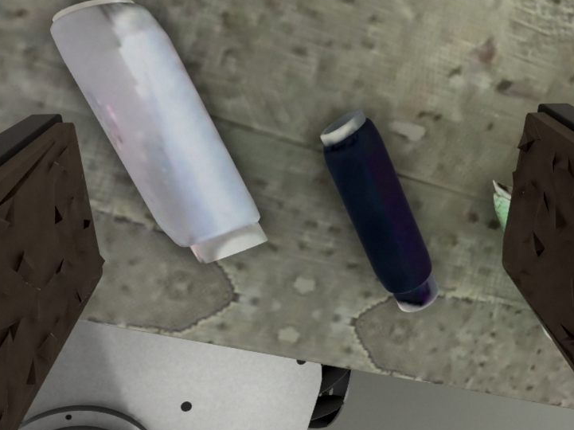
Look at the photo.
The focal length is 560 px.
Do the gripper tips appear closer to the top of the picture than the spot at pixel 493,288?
yes
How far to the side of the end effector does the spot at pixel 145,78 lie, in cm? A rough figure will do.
3 left
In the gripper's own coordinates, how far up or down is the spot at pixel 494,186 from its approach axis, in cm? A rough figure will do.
3 down
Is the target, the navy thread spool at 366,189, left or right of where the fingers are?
right
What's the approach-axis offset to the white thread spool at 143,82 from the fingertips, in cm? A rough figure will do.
4
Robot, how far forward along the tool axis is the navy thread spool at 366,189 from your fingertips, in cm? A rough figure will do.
5
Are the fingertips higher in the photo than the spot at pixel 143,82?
no
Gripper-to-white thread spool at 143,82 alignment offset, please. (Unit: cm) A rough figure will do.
3 left; 1 up
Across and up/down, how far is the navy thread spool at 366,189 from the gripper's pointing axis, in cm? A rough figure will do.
2 right; 2 down
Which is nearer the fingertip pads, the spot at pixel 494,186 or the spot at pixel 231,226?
spot at pixel 231,226
